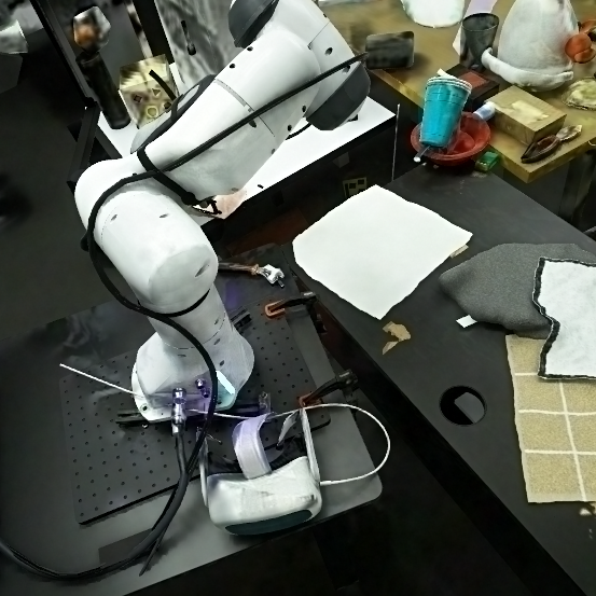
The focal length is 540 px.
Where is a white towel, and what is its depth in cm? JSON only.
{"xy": [336, 252], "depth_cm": 114.3}
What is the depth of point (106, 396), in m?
1.012
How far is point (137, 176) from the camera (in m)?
0.640
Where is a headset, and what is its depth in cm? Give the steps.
Position in the image: (252, 503)
Edges: (201, 486), (316, 462)
Size in pixels = √((316 − 201)² + (486 − 462)²) = 117 px
True size ≈ 18.0 cm
Distance = focal length × true size / size in pixels = 540 × 18.0 / 117 = 83.1 cm
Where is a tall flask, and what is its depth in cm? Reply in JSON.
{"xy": [104, 91], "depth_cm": 161.7}
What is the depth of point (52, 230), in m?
2.552
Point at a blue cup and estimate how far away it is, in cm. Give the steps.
Position in the image: (437, 110)
Edges: (424, 104), (457, 118)
Size in pixels = √((457 − 424)² + (118 − 104)²) = 36 px
True size ≈ 7.7 cm
Distance = focal length × true size / size in pixels = 540 × 7.7 / 36 = 115.5 cm
